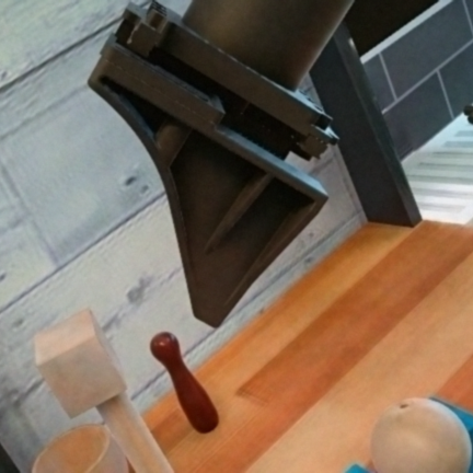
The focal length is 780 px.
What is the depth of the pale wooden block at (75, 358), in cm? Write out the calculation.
True size ≈ 4.0 cm
Edges: (57, 324), (99, 403)
Size in pixels = √((99 - 57)² + (403 - 324)²) = 89 px
Depth = focal length · true size / size in pixels = 780 · 4.0 / 89 = 35.1 cm
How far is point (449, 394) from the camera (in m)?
0.414
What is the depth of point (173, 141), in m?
0.293
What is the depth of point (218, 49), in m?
0.295
